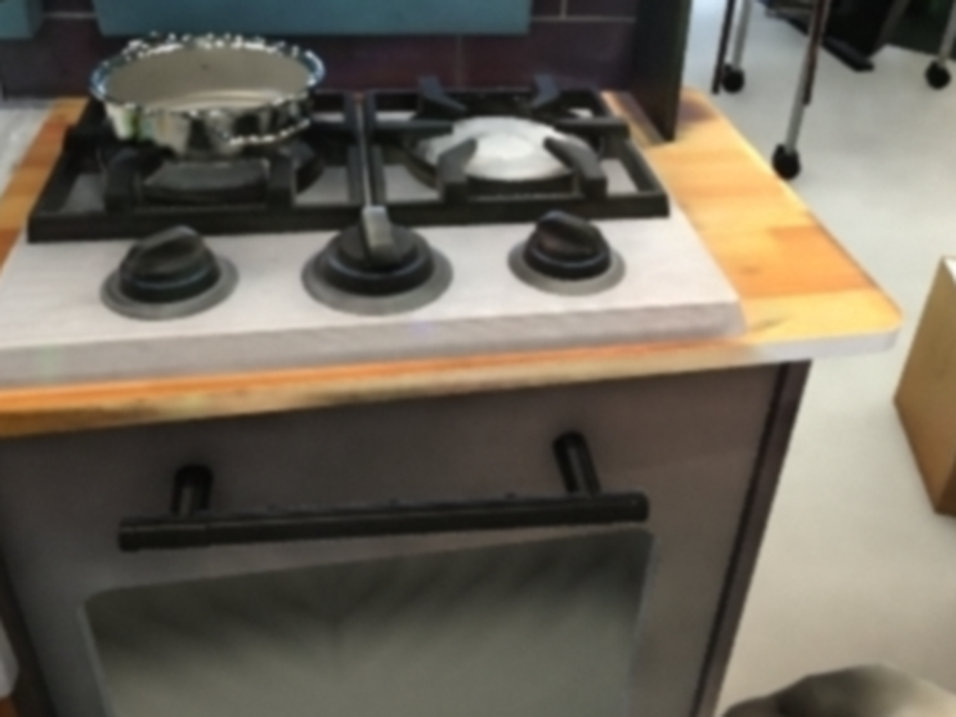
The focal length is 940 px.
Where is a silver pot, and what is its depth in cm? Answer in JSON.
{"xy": [160, 100], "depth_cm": 45.6}
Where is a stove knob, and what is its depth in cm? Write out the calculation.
Location: (173, 255)
Edges: (117, 284), (213, 252)
Span in the image = √((213 − 117)² + (284 − 252)²) = 101 px
True span ≈ 3.7 cm
Distance from the camera = focal length × true span ÷ span in the image = 940 × 3.7 ÷ 101 = 34.4 cm
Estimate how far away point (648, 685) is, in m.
0.536
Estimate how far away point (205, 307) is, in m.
0.354
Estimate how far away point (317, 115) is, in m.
0.514
